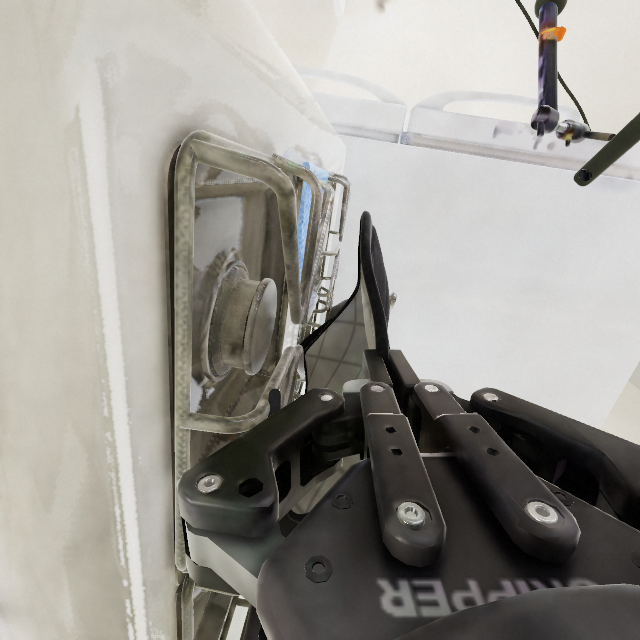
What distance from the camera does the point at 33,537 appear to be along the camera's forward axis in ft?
0.22

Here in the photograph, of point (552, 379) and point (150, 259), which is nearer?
point (150, 259)

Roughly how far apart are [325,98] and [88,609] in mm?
819

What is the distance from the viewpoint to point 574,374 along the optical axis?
87.1 centimetres

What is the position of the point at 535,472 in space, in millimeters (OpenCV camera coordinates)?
(70, 50, 114)

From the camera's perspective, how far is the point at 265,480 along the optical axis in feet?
0.27

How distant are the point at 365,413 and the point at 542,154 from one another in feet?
2.71

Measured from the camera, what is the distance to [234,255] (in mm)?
233

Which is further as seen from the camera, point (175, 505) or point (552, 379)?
point (552, 379)

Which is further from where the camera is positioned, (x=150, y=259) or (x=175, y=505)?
(x=175, y=505)

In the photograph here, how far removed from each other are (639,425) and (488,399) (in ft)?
5.82

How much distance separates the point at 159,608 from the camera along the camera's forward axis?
6.86 inches

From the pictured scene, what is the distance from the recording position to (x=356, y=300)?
0.32 meters

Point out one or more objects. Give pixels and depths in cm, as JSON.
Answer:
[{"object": "burner grate", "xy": [201, 150], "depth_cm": 10.9}, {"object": "burner cap", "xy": [260, 333], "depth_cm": 22.1}]

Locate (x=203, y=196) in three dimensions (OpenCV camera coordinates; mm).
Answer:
(-58, -62, 174)

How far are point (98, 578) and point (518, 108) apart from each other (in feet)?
6.74

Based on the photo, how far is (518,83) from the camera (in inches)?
61.01

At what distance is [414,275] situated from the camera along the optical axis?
32.54 inches
